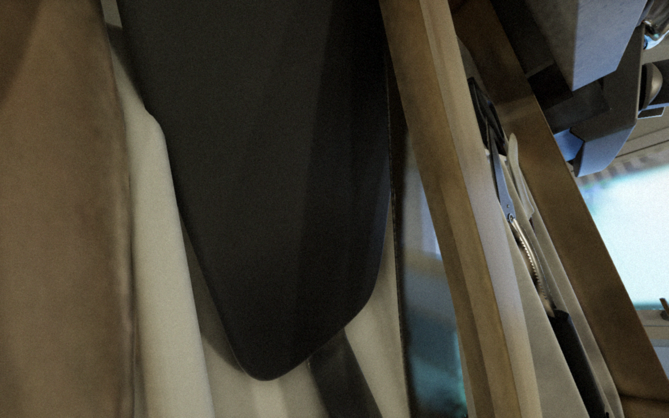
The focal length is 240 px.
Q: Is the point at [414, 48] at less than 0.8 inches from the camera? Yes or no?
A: No.
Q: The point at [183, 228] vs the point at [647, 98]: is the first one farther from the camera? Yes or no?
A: No.
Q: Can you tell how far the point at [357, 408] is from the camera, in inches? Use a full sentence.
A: The camera sees the point at [357, 408] at a depth of 3.4 inches.
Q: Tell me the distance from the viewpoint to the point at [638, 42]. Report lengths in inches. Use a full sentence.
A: In this image, the depth of the point at [638, 42] is roughly 10.2 inches.
